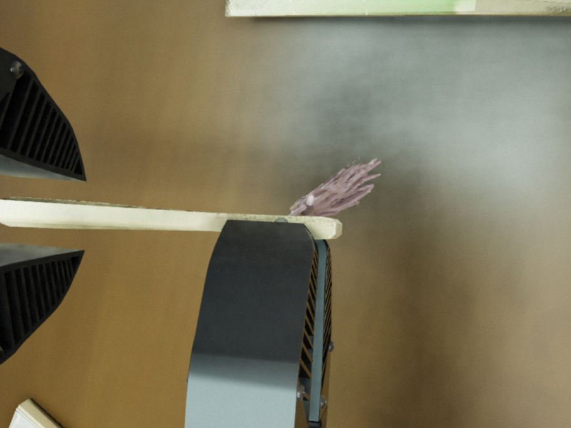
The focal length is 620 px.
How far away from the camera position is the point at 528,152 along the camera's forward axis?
282 millimetres

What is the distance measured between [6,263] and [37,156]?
0.094 feet

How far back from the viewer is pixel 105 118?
36.3cm

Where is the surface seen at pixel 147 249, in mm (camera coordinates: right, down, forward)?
(-83, 21, 371)

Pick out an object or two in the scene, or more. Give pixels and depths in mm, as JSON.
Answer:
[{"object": "white folding fan", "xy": [172, 220], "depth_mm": 180}]

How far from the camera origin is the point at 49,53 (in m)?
0.37

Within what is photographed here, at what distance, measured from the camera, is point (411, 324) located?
1.047 feet

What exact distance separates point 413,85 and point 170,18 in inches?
5.40

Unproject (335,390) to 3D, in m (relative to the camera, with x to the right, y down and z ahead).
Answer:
(0.028, 0.098, 0.343)

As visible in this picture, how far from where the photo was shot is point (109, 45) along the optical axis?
1.153 feet

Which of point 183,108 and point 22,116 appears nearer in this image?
point 22,116

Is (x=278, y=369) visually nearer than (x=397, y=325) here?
Yes

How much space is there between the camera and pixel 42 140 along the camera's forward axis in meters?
0.16

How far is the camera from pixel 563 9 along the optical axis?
245 mm

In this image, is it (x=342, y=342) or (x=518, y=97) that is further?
(x=342, y=342)

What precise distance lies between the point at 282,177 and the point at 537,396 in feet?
0.55

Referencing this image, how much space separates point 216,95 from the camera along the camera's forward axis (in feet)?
1.09

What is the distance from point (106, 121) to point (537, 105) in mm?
235
